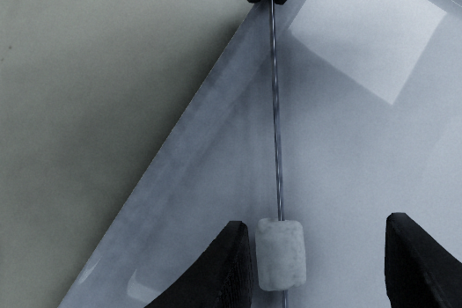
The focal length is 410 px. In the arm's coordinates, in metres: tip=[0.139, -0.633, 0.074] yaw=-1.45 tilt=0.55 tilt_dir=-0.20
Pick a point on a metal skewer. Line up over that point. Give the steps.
Metal skewer: pixel (272, 31)
Going straight down, the gripper lands at: (297, 232)
Gap right in the picture ≈ -0.007 m
Gap up in the picture ≈ 0.077 m
Picture right, in the arm's axes = (cos(yaw), sin(yaw)) = (cos(-1.45), sin(-1.45)) = (0.121, -0.993)
Picture up, in the arm's axes = (-sin(yaw), cos(yaw)) = (0.993, 0.121)
Move = gap right × picture right + gap up × picture up = -0.007 × (0.121, -0.993) + 0.077 × (0.993, 0.121) = (0.076, 0.016) m
Target = tip + move = (0.139, -0.633) + (0.076, 0.016) = (0.215, -0.617) m
Distance to move = √(0.076² + 0.016²) = 0.078 m
Already lined up (within 0.02 m)? 0.078 ≥ 0.02, so no
